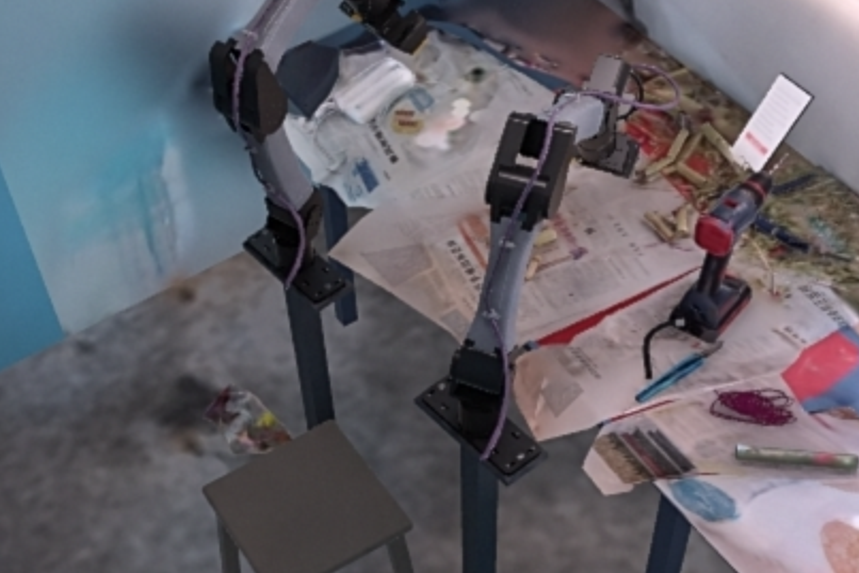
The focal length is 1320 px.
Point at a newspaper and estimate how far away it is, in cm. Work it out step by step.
Pixel: (555, 403)
Edges: (520, 408), (823, 287)
Size in the image = √((823 - 520)² + (408 - 287)²) = 326 px
Actual size ≈ 51.0 cm
Distance = focal length × actual size / size in the image = 1320 × 51.0 / 326 = 206.5 cm
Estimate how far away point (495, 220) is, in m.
1.79
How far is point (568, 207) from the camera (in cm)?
223.1
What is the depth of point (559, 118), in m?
1.78
